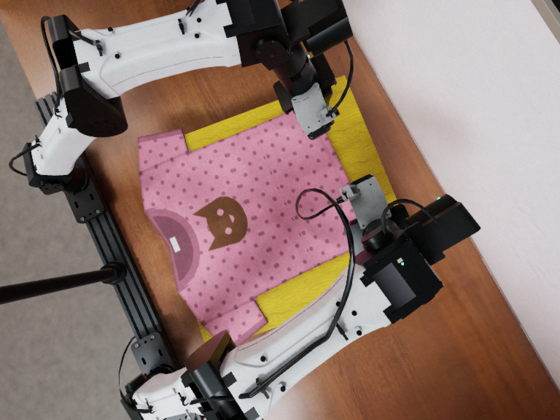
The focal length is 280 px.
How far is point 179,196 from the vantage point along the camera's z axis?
0.601 meters

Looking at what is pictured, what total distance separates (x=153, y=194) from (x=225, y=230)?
175 mm

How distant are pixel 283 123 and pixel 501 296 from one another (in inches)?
24.79

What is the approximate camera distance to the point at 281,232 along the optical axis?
59.0 cm

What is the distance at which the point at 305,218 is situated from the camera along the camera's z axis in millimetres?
455

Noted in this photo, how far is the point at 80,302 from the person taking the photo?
4.615 feet

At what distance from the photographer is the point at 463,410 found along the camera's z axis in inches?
24.93

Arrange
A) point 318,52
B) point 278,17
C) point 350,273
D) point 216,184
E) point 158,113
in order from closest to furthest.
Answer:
point 350,273 → point 278,17 → point 318,52 → point 216,184 → point 158,113

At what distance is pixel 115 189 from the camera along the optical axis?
2.277ft

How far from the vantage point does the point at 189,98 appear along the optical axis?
71.0cm

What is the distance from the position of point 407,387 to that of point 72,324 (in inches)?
60.26

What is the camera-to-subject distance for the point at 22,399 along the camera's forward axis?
137.1 centimetres

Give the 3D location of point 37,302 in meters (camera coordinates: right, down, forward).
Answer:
(-1.219, 0.461, 1.411)

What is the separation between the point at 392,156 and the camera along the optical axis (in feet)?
2.252

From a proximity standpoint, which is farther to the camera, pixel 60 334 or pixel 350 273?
pixel 60 334

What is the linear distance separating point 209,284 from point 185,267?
0.061 metres

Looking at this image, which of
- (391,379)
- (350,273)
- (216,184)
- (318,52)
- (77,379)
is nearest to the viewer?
(350,273)

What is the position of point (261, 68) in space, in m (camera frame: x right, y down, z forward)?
(-0.047, -0.359, 0.713)

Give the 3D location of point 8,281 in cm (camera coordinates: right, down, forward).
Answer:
(-138.0, 35.8, 142.3)

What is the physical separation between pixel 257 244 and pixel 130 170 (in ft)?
1.251

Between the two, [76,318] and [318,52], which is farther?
[76,318]

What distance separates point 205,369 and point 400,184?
0.585 m

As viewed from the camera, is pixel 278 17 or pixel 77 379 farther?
pixel 77 379
